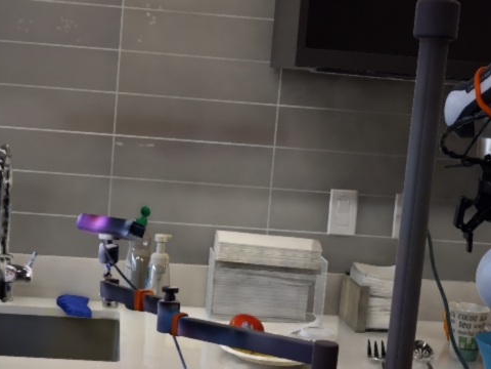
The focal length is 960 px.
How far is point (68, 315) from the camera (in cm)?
226.4
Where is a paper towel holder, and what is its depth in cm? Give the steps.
Pixel: (261, 297)
Endpoints: (207, 282), (325, 292)
Apparent span = sqrt((325 - 207)**2 + (292 - 282)**2) = 118 px
Physical span ~ 28.3 cm
Depth = focal length * physical span / apparent span = 960 * 28.3 / 118 = 230.2 cm
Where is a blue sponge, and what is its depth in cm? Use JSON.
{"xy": [74, 304], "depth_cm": 225.2}
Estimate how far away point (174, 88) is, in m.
2.332
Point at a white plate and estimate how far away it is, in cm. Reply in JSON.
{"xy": [257, 359], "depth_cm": 189.3}
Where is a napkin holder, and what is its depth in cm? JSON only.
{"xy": [352, 292], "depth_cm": 229.4}
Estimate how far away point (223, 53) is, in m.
2.331
